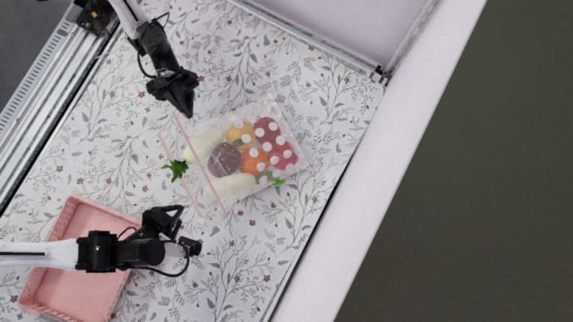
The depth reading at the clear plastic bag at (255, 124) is 146 centimetres.
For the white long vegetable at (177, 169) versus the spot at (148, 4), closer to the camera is the white long vegetable at (177, 169).
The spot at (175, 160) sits 141 centimetres from the camera.
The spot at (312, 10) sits 158 centimetres from the camera.
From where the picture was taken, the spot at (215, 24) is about 163 centimetres away.
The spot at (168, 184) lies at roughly 154 centimetres from the camera.
